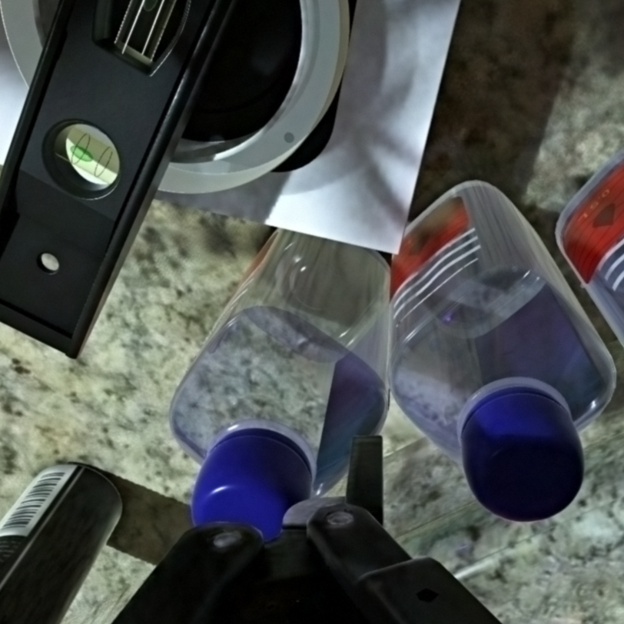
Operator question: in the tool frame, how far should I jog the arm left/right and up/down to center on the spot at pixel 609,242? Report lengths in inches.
right: 2.0 inches, up: 1.6 inches
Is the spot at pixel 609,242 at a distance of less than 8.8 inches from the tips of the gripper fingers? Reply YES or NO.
YES
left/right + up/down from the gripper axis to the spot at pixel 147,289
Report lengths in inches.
left: 5.8 inches, up: 0.2 inches
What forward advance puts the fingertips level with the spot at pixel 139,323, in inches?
7.4 inches
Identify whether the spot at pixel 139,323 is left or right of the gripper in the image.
left
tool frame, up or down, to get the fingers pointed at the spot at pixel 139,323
down
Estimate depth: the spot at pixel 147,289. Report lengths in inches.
13.4 inches
